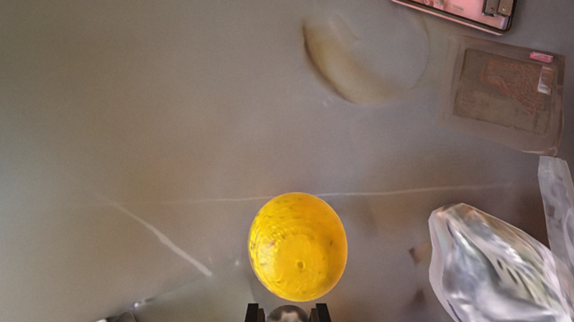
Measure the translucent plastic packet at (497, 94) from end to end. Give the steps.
Actual size ≈ 14.2 cm
Edges: (441, 83), (563, 107)
Apparent size = √((563 - 441)² + (107 - 83)²) = 124 px
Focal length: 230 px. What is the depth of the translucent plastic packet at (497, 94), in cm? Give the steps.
Depth = focal length · actual size / apparent size = 230 · 14.2 / 124 = 26.3 cm
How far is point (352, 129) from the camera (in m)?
0.270
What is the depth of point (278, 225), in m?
0.164
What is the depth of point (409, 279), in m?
0.257
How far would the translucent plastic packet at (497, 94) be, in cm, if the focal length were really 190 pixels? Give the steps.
Depth = focal length · actual size / apparent size = 190 · 14.2 / 124 = 21.8 cm
